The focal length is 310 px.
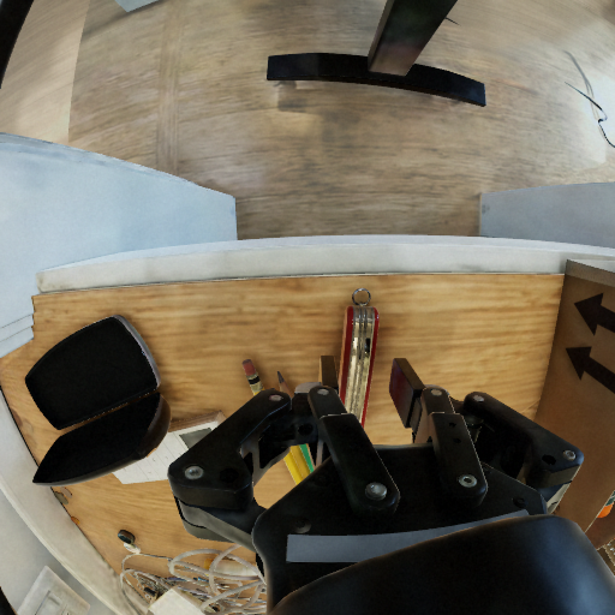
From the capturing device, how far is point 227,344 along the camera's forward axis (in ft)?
0.621

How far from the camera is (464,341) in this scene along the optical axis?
0.611 ft

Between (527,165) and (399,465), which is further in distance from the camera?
(527,165)

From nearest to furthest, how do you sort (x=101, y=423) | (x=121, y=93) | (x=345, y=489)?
1. (x=345, y=489)
2. (x=101, y=423)
3. (x=121, y=93)

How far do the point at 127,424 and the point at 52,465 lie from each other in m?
0.104

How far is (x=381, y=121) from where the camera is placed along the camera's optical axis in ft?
2.595

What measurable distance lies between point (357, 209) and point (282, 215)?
0.216 m

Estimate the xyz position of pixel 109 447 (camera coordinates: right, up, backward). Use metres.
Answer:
(-0.147, -0.104, -0.185)

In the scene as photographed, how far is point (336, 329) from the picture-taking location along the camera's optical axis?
0.185m

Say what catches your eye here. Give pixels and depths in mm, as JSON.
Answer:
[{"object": "tangled cables", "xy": [261, 584], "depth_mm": 210}, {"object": "long yellow pencil", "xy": [252, 378], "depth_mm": 187}, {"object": "black glasses case", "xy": [59, 387], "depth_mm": 203}, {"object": "red pocketknife", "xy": [362, 335], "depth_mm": 166}]

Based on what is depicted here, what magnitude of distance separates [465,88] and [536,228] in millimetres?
453

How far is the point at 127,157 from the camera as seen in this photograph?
82.7 cm

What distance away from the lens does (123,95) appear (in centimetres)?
76.2

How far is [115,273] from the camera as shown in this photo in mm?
185

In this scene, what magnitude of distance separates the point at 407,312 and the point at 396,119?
0.849m

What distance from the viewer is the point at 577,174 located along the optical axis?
786mm

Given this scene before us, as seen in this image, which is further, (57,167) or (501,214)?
(501,214)

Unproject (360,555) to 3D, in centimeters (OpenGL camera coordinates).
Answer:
(1.1, -5.3, -5.2)
